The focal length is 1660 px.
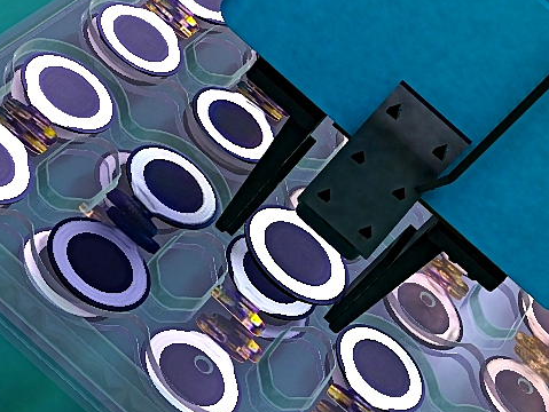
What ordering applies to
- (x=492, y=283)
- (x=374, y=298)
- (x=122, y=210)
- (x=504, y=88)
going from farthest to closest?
(x=122, y=210), (x=374, y=298), (x=492, y=283), (x=504, y=88)

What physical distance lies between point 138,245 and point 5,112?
0.074 m

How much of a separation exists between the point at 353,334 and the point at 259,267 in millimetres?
126

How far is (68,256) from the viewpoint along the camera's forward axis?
0.609 m

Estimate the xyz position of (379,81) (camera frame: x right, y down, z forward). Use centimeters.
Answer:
(3.1, -3.6, 48.6)

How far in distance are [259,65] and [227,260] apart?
16.1 cm

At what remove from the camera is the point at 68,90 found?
0.673m

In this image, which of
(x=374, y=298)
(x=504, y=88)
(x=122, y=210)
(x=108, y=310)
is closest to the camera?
(x=504, y=88)

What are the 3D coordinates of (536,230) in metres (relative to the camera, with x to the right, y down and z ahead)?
(0.077, 0.007, 0.488)

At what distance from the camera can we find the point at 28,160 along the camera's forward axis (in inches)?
24.86

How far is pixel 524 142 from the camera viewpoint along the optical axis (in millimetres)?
473

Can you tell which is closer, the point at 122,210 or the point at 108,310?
the point at 108,310

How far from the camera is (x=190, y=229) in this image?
66.2 centimetres

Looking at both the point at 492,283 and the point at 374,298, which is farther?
the point at 374,298

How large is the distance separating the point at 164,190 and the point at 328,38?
195 millimetres

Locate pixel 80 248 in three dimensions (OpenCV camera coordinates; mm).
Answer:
(-72, 16, 616)

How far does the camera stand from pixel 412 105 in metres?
0.483

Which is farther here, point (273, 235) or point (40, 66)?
point (40, 66)

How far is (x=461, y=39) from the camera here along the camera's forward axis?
464 millimetres

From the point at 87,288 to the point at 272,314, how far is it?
85mm

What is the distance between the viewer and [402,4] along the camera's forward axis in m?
0.467

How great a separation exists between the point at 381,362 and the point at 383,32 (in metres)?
0.229

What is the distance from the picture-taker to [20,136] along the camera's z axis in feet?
2.099
